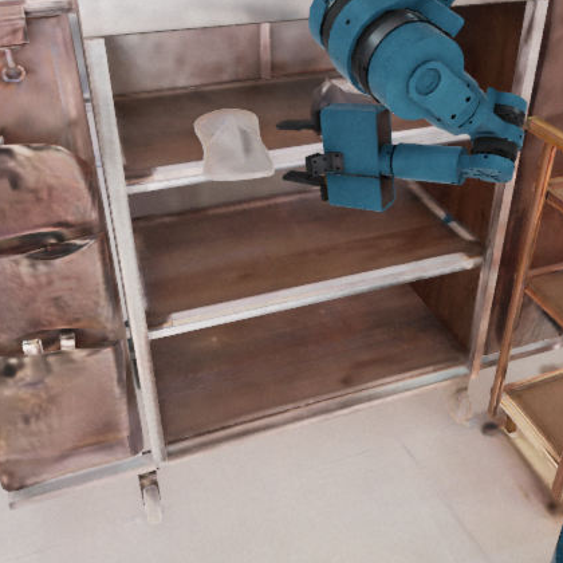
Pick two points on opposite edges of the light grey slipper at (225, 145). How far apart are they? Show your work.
Actual span ≈ 9.8 cm
Edge pixels: (203, 150), (261, 139)
Span in the image = √((261 - 203)² + (150 - 139)²) = 59 px
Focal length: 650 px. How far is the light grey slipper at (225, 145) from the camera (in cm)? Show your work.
Distance = focal length · actual span / span in the image = 650 · 9.8 / 59 = 108.0 cm
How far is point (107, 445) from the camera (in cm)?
129.4
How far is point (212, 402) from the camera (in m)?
1.439
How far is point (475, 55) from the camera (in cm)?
133.7
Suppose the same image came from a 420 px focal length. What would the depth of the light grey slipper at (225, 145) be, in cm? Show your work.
Distance = focal length · actual span / span in the image = 420 · 9.8 / 59 = 69.8 cm
